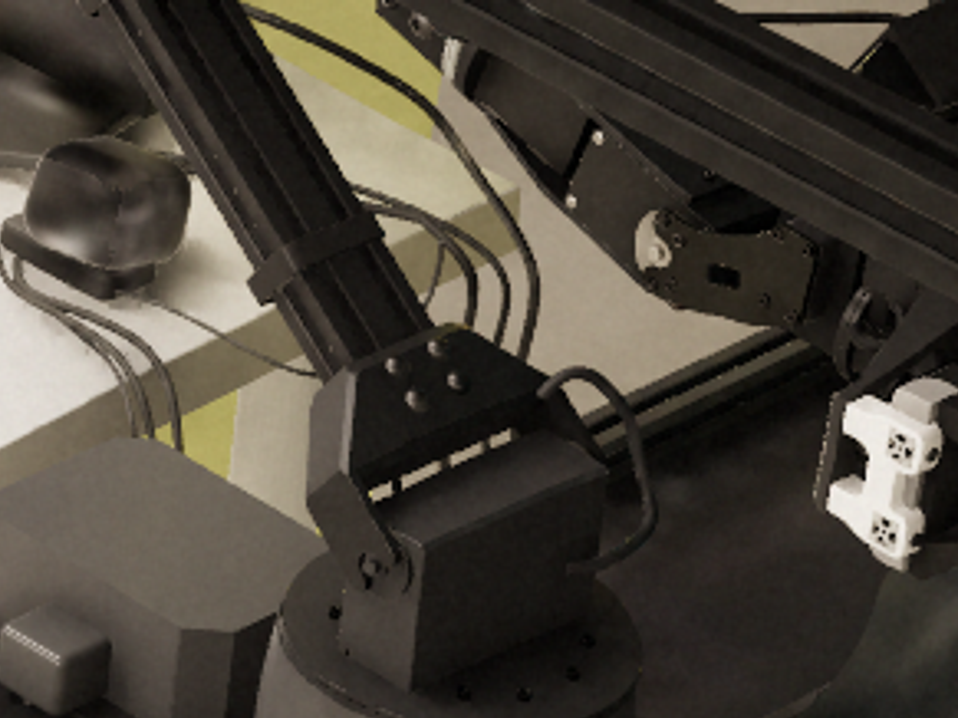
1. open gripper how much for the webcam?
0.06 m
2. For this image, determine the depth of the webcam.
3.22 m
